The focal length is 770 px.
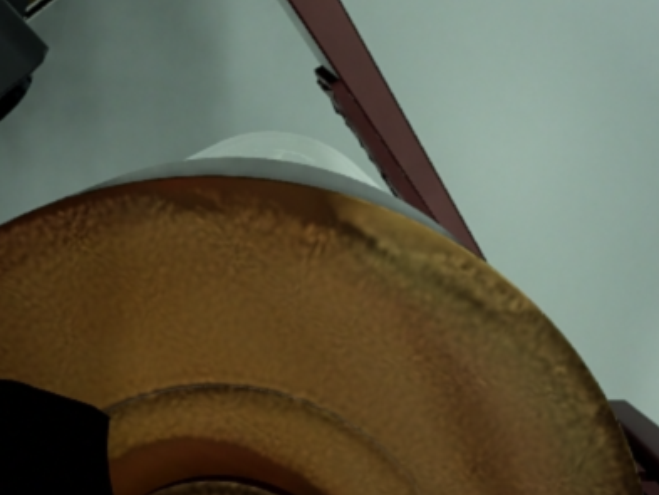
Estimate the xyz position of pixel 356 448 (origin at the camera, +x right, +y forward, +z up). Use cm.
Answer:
(0.2, 7.0, -1.8)

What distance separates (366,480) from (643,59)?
0.674ft

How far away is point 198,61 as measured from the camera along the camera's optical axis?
23.1 centimetres

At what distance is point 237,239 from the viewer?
64 millimetres

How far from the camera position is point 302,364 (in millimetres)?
66

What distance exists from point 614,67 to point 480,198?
56mm

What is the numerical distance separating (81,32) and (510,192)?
14.0 cm

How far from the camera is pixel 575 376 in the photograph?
6.8cm

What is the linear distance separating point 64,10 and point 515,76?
13.7cm

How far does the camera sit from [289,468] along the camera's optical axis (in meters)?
0.070

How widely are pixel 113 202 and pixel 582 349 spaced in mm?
218

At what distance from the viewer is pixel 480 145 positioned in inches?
9.44

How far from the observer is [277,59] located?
0.232 meters

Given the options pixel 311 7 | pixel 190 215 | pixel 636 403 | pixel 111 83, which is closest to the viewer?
pixel 190 215

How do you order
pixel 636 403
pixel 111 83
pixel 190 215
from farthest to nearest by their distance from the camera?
pixel 636 403 → pixel 111 83 → pixel 190 215

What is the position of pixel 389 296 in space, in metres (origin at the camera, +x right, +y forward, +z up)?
(0.005, 0.066, -0.004)

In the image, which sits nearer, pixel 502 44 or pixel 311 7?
pixel 311 7

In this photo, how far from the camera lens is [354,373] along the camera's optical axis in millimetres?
67

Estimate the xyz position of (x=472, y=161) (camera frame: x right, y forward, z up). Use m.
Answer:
(0.044, 0.241, 0.026)

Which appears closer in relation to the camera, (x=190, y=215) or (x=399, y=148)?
(x=190, y=215)

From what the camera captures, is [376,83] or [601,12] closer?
[376,83]

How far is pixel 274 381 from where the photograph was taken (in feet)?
0.218
